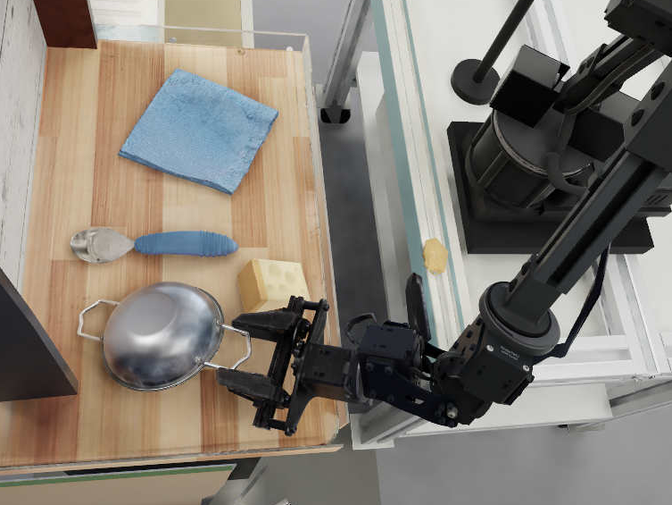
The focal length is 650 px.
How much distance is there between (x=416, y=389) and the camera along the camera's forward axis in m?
0.406

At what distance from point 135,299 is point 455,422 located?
0.247m

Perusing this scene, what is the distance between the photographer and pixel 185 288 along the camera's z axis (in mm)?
491

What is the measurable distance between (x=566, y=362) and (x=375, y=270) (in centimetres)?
56.4

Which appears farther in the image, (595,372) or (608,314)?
(608,314)

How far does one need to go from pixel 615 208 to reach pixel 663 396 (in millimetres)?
631

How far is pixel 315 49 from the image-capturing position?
4.323 feet

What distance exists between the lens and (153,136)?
582mm

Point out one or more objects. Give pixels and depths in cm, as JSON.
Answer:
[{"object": "spoon", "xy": [195, 241], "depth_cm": 54.0}, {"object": "blue cloth", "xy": [209, 131], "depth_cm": 59.8}, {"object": "silver metal pot", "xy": [141, 337], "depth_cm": 46.0}]

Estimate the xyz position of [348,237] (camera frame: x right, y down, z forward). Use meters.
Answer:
(0.022, -0.027, 1.165)

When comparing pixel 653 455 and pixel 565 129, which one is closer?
pixel 565 129

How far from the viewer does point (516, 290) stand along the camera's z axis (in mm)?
357

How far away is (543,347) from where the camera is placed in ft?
1.181

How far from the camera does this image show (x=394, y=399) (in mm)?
415

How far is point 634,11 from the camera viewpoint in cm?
25.8

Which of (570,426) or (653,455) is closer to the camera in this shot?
(570,426)

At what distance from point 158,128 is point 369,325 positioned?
0.288 m

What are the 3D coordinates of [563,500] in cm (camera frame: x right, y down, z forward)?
(36.9, 40.1, 105.5)
